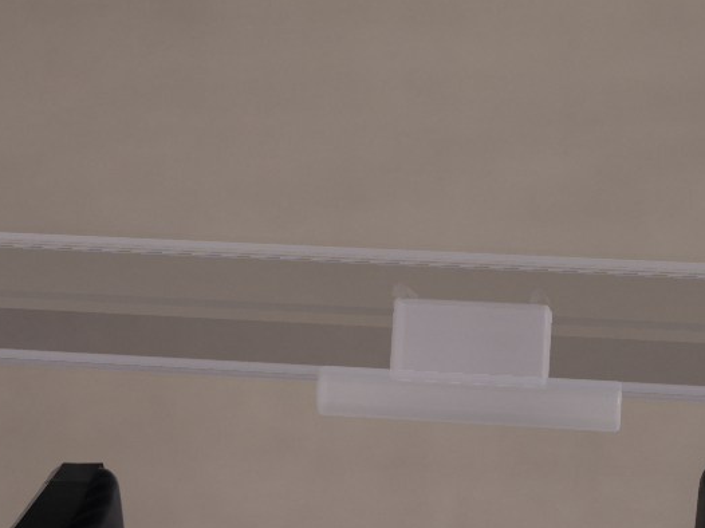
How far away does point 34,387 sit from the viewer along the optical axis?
0.905ft

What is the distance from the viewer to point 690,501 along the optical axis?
25.6 cm

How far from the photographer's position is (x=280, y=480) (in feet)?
0.877

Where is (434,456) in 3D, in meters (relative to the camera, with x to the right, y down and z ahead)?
(0.013, 0.031, 0.263)

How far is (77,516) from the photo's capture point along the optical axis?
0.144 metres

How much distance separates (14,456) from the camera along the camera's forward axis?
275mm

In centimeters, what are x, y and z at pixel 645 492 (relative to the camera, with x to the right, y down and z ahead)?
(4.6, 3.6, 25.7)

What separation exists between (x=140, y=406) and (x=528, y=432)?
6.4 cm

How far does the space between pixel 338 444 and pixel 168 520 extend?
0.031 metres

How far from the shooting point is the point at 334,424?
10.50 inches

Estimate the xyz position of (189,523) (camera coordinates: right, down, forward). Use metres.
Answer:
(-0.027, 0.043, 0.269)

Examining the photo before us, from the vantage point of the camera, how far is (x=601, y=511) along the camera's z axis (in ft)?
0.847

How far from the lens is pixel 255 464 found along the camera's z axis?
26.8 cm

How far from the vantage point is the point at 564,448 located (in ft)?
0.853
